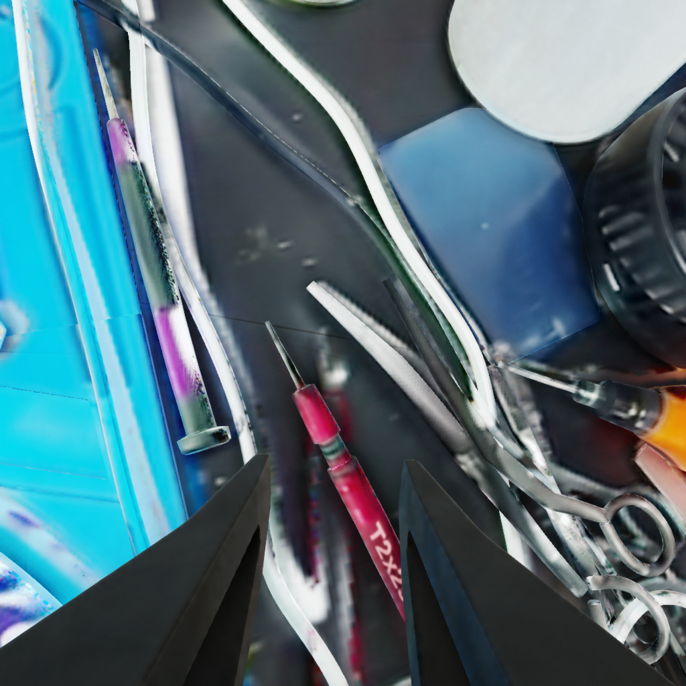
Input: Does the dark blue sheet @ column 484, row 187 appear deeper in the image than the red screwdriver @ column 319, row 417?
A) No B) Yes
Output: B
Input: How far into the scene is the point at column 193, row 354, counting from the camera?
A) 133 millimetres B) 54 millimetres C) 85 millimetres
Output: A
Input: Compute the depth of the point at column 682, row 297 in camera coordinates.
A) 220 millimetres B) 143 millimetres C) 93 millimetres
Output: B
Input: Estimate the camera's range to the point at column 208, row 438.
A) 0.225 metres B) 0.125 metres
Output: B
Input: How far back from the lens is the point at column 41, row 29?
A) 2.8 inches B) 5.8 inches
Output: B
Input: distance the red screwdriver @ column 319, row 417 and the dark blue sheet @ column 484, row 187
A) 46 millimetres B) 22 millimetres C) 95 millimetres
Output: C
